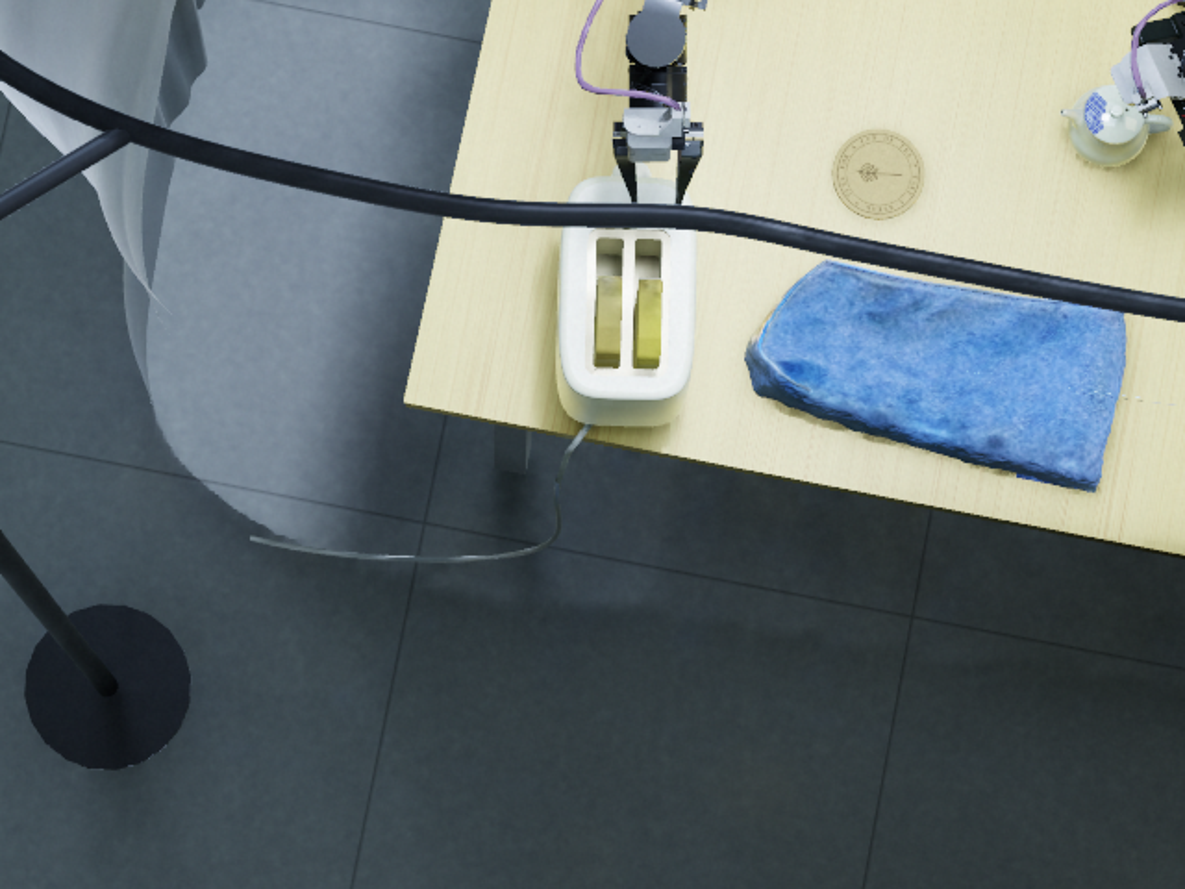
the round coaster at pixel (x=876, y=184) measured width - 0.3ft.
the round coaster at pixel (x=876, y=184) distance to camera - 15.1ft.
